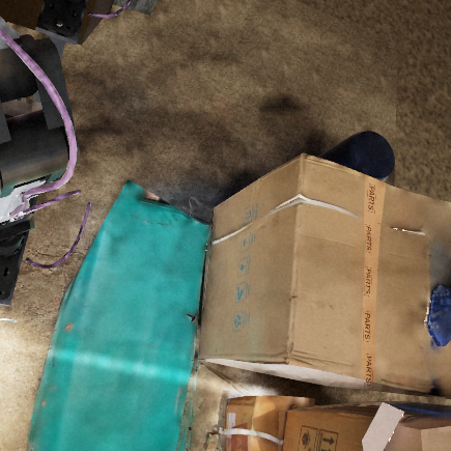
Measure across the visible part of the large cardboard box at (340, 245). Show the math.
Actual span: about 59.2 cm
Opposite edges: (325, 385), (349, 168)
Apparent span = sqrt((349 - 325)^2 + (385 - 168)^2) = 218 px
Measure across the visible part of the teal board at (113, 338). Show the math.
Actual span: about 45.4 cm
Opposite edges: (54, 327), (194, 355)
Apparent span = sqrt((194 - 54)^2 + (355 - 327)^2) = 143 px
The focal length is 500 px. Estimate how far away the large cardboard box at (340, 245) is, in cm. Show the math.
Distance = focal length * actual span / apparent span = 500 * 59.2 / 218 = 135.8 cm
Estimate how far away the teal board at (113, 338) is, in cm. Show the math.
Distance = focal length * actual span / apparent span = 500 * 45.4 / 143 = 158.7 cm
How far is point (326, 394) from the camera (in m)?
1.807
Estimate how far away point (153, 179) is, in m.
1.791
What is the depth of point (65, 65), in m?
1.787
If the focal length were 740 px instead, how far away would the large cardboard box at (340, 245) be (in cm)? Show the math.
Distance = focal length * actual span / apparent span = 740 * 59.2 / 218 = 201.0 cm
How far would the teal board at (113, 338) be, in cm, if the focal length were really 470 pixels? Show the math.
Distance = focal length * actual span / apparent span = 470 * 45.4 / 143 = 149.2 cm
